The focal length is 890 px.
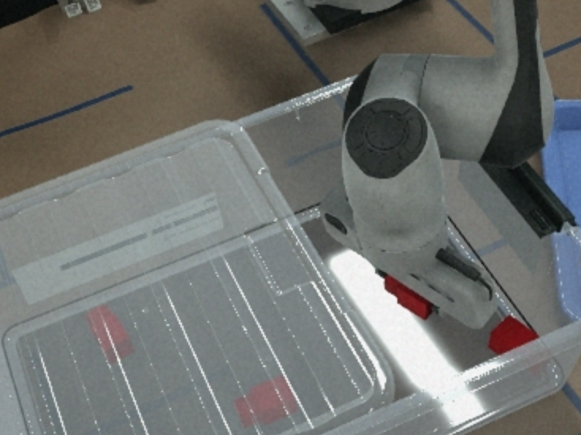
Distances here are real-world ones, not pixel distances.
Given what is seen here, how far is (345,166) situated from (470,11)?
25.10 inches

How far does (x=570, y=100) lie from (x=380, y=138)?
1.593 ft

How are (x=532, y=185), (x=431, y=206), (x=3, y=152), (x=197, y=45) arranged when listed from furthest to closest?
(x=197, y=45) → (x=3, y=152) → (x=532, y=185) → (x=431, y=206)

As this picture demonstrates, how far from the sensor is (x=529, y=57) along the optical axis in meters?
0.770

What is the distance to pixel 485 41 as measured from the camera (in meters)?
1.268

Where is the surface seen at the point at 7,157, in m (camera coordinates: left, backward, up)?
(0.384, -1.203, 0.082)

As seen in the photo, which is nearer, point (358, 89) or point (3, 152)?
point (358, 89)

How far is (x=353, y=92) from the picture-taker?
2.746 ft

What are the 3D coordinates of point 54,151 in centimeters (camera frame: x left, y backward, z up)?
(31.9, -120.3, 9.0)

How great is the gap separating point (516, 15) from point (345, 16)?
1.747ft

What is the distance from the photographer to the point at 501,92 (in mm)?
784

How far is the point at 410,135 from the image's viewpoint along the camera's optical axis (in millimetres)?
742

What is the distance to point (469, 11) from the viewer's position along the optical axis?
1311 millimetres

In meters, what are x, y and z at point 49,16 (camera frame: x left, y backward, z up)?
(0.374, -1.387, 0.312)

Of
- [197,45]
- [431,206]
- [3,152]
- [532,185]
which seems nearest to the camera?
[431,206]

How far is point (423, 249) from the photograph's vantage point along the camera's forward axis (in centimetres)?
83.7

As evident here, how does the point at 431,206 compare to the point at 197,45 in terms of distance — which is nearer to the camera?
the point at 431,206

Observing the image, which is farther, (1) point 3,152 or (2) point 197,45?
(2) point 197,45

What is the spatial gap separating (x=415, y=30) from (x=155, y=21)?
0.389 metres

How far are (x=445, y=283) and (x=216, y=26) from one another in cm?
64.5

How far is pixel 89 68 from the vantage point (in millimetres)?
1303

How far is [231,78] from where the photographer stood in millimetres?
1264

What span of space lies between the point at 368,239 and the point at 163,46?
0.610 metres
